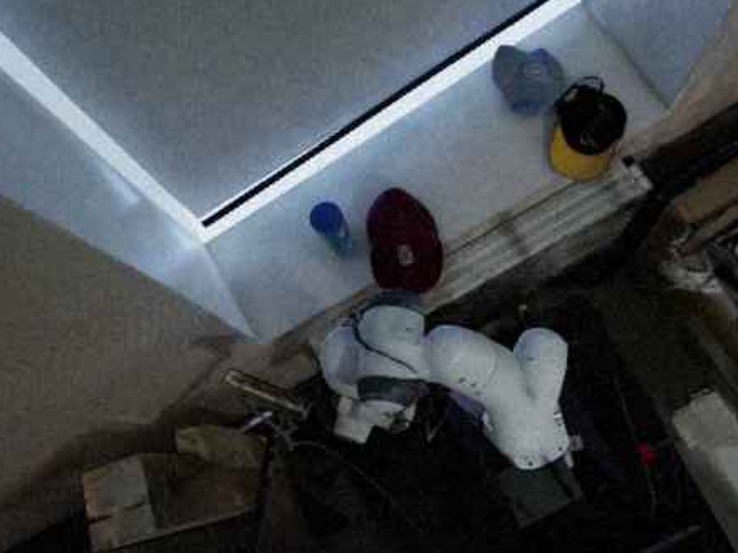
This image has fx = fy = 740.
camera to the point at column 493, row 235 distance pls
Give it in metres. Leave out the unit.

2.07

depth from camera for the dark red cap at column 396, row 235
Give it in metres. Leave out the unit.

1.81

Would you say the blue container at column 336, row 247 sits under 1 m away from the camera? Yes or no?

no

